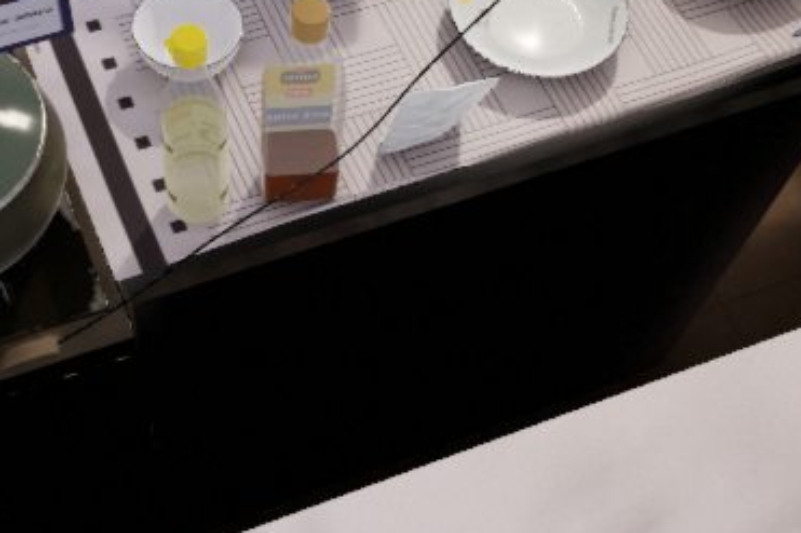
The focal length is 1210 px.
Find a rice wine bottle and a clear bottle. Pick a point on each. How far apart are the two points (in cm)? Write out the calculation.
Rice wine bottle: pixel (288, 154), depth ≈ 114.4 cm
Clear bottle: pixel (204, 124), depth ≈ 106.6 cm
Offset across the image ≈ 7.4 cm
Depth offset = 114.4 - 106.6 = 7.8 cm
Distance = √(offset across the image² + depth offset²) = √(7.4² + 7.8²) = 10.8 cm
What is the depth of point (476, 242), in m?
1.385
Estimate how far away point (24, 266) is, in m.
1.229
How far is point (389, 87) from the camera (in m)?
1.298
